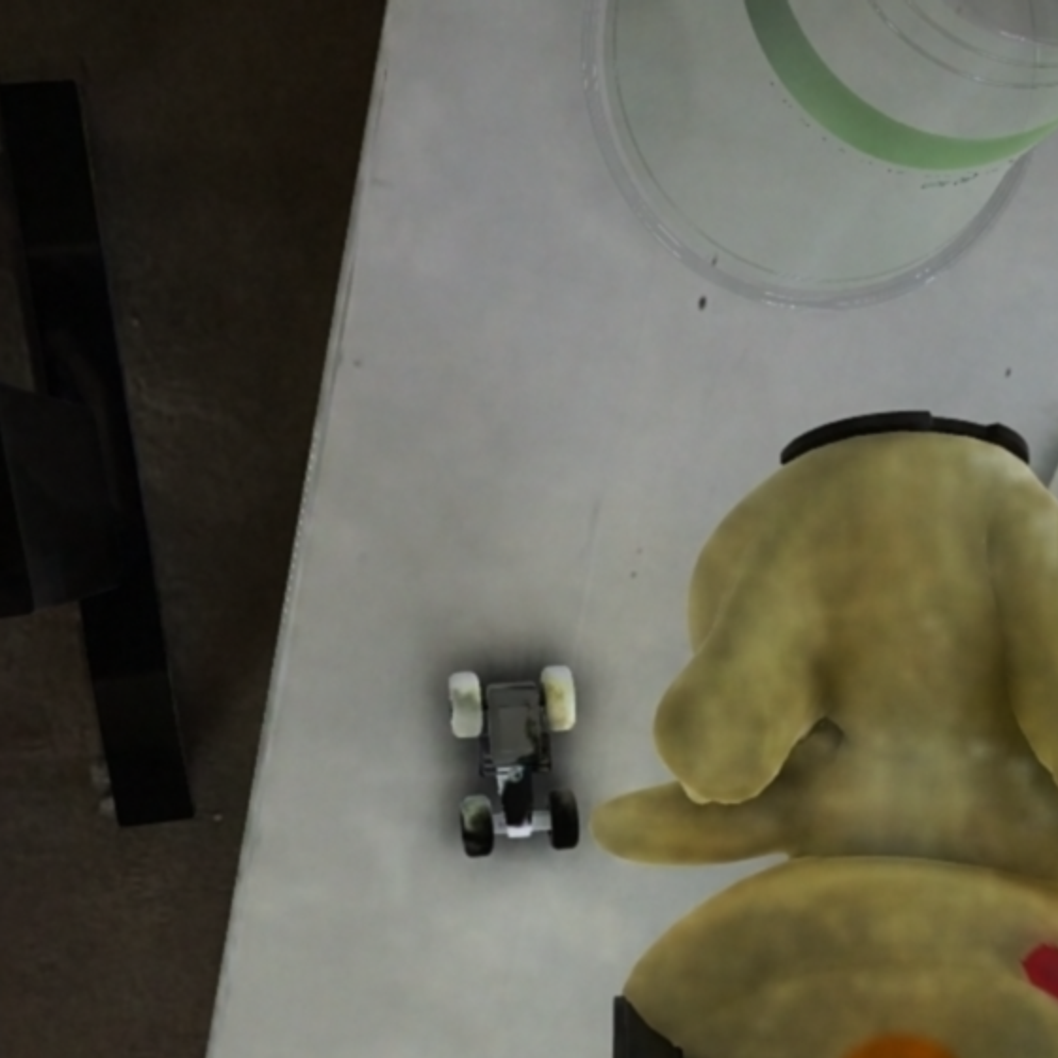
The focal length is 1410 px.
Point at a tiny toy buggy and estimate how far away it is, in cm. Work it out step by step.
Location: (525, 753)
Opposite edges: (510, 682), (524, 835)
Span in the image = sqrt((524 - 510)^2 + (835 - 682)^2) = 154 px
Real span ≈ 3.3 cm
Distance = focal length * real span / span in the image = 1410 * 3.3 / 154 = 30.2 cm
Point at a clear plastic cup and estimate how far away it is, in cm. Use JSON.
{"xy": [742, 132], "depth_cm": 23.9}
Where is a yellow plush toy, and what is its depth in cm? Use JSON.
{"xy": [936, 970], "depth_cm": 13.1}
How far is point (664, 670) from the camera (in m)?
0.299
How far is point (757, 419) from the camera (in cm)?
29.2
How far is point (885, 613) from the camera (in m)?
0.147
